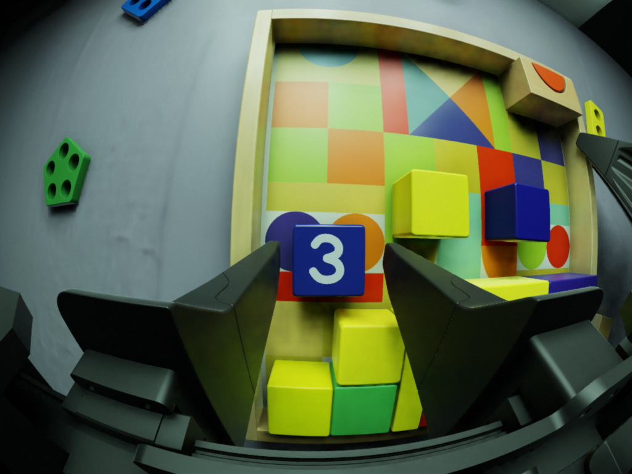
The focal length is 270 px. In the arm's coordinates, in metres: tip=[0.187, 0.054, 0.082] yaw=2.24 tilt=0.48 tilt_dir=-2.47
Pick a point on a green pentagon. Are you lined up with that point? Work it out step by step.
Green pentagon: at (75, 152)
Spot straight below the gripper: (328, 252)
Error right in the image ≈ -0.174 m
Error up in the image ≈ 0.064 m
Image right, in the arm's axes = (cos(yaw), sin(yaw)) = (cos(2.24), sin(2.24)) = (-0.620, 0.784)
Image up, in the arm's axes = (-sin(yaw), cos(yaw)) = (-0.784, -0.620)
Move = error right * image right + error up * image up = -0.174 * (-0.620, 0.784) + 0.064 * (-0.784, -0.620) = (0.058, -0.176) m
Target = tip + move = (0.187, 0.054) + (0.058, -0.176) = (0.245, -0.122) m
Distance to move = sqrt(0.058^2 + (-0.176)^2) = 0.185 m
Lined up (within 0.02 m)? 0.185 >= 0.02, so no
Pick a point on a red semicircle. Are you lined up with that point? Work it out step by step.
Red semicircle: at (552, 82)
Spot straight below the gripper: (328, 252)
Error right in the image ≈ 0.150 m
Error up in the image ≈ 0.112 m
Image right, in the arm's axes = (cos(yaw), sin(yaw)) = (cos(2.24), sin(2.24)) = (-0.620, 0.784)
Image up, in the arm's axes = (-sin(yaw), cos(yaw)) = (-0.784, -0.620)
Move = error right * image right + error up * image up = 0.150 * (-0.620, 0.784) + 0.112 * (-0.784, -0.620) = (-0.181, 0.048) m
Target = tip + move = (0.187, 0.054) + (-0.181, 0.048) = (0.006, 0.102) m
Distance to move = sqrt((-0.181)^2 + 0.048^2) = 0.187 m
Lined up (within 0.02 m)? 0.187 >= 0.02, so no
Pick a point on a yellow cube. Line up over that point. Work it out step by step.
Yellow cube: at (416, 205)
Spot straight below the gripper: (328, 252)
Error right in the image ≈ 0.035 m
Error up in the image ≈ 0.020 m
Image right, in the arm's axes = (cos(yaw), sin(yaw)) = (cos(2.24), sin(2.24)) = (-0.620, 0.784)
Image up, in the arm's axes = (-sin(yaw), cos(yaw)) = (-0.784, -0.620)
Move = error right * image right + error up * image up = 0.035 * (-0.620, 0.784) + 0.020 * (-0.784, -0.620) = (-0.037, 0.015) m
Target = tip + move = (0.187, 0.054) + (-0.037, 0.015) = (0.150, 0.069) m
Distance to move = sqrt((-0.037)^2 + 0.015^2) = 0.040 m
Already lined up (within 0.02 m)? 0.040 >= 0.02, so no
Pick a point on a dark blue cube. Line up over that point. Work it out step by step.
Dark blue cube: at (505, 211)
Spot straight below the gripper: (328, 252)
Error right in the image ≈ 0.092 m
Error up in the image ≈ 0.021 m
Image right, in the arm's axes = (cos(yaw), sin(yaw)) = (cos(2.24), sin(2.24)) = (-0.620, 0.784)
Image up, in the arm's axes = (-sin(yaw), cos(yaw)) = (-0.784, -0.620)
Move = error right * image right + error up * image up = 0.092 * (-0.620, 0.784) + 0.021 * (-0.784, -0.620) = (-0.074, 0.059) m
Target = tip + move = (0.187, 0.054) + (-0.074, 0.059) = (0.113, 0.113) m
Distance to move = sqrt((-0.074)^2 + 0.059^2) = 0.095 m
Already lined up (within 0.02 m)? 0.095 >= 0.02, so no
